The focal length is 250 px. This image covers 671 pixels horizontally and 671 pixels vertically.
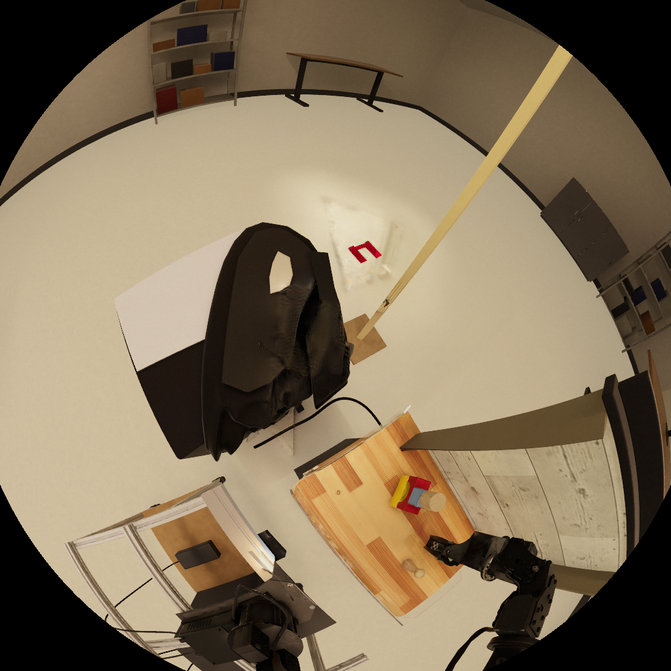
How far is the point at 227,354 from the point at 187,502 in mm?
275

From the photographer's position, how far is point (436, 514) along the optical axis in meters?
0.376

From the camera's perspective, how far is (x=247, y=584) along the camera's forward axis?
17.07 inches

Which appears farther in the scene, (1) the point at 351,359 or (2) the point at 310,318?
(1) the point at 351,359

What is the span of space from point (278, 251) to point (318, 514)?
0.545m

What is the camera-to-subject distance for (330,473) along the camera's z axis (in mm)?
378

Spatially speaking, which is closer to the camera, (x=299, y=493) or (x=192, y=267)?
(x=299, y=493)

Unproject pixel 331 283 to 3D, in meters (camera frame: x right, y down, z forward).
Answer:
(-0.008, -0.111, 0.534)

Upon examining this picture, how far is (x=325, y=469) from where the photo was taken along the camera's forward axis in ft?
1.243

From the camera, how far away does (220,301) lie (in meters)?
0.485

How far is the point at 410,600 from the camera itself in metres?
0.285

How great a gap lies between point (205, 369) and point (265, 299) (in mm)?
180

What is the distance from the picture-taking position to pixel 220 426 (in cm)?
38.5

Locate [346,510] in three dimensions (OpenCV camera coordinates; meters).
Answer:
(0.018, 0.294, 0.356)

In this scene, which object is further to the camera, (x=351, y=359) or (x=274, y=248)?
(x=351, y=359)

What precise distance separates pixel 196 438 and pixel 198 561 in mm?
505

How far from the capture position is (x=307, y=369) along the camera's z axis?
433mm
